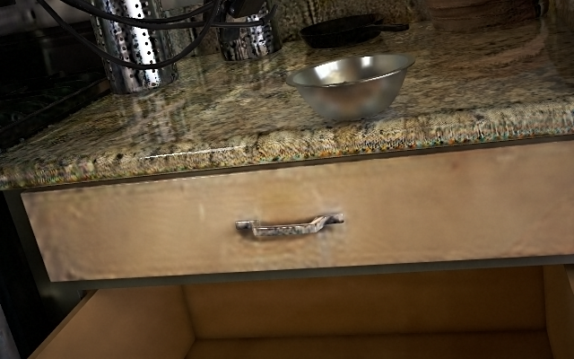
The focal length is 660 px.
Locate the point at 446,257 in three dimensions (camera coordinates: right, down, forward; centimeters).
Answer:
(17.6, 8.6, 72.9)

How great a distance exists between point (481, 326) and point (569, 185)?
0.443 metres

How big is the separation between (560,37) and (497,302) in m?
0.409

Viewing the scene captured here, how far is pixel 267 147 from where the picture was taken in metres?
0.711

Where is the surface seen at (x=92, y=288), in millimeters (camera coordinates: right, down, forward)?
(-260, 146, 881)

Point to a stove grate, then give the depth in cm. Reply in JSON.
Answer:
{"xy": [30, 99], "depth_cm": 105.3}

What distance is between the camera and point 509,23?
40.95 inches

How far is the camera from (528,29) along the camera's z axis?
98.4cm

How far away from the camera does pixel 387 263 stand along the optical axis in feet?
2.454

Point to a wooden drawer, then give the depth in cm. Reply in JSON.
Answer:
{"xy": [415, 213], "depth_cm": 71.7}

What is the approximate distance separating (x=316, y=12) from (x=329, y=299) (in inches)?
21.91

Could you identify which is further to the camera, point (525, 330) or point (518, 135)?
point (525, 330)

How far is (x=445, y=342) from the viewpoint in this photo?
104.2cm

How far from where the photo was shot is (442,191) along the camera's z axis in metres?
0.701

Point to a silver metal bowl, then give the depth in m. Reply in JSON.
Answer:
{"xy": [381, 79], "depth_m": 0.661}

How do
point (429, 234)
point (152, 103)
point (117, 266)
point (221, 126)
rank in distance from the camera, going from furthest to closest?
point (152, 103)
point (117, 266)
point (221, 126)
point (429, 234)

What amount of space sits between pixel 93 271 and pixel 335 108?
391mm

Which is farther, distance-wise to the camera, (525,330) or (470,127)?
(525,330)

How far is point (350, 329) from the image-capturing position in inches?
43.52

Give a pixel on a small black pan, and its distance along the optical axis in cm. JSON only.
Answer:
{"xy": [345, 27], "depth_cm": 125.6}

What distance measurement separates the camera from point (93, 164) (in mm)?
768
